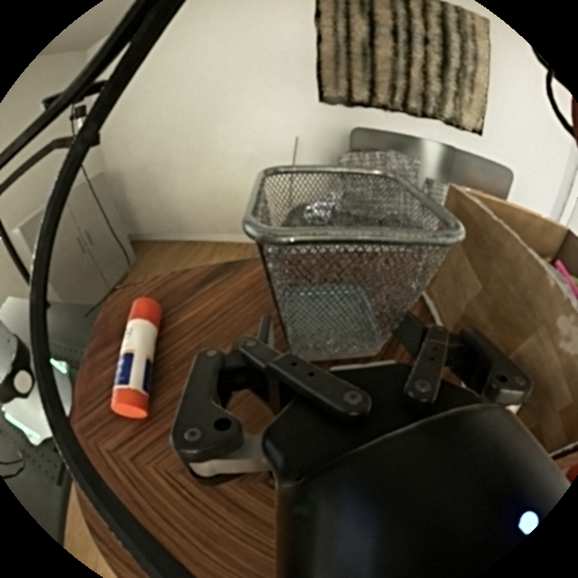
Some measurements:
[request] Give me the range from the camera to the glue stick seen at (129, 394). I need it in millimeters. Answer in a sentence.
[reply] Measured from the camera, the glue stick seen at (129, 394) is 117 mm away.
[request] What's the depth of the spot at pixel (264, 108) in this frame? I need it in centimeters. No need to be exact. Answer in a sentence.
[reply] The spot at pixel (264, 108) appears at a camera distance of 137 cm.
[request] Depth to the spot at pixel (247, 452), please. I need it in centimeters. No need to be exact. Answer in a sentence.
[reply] Measured from the camera, the spot at pixel (247, 452) is 6 cm away.
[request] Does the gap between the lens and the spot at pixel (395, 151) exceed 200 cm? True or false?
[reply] False.
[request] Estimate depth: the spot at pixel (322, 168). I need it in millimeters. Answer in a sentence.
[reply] From the viewpoint of this photo, the spot at pixel (322, 168) is 144 mm away.
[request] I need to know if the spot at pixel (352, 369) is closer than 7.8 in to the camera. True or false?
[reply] True.
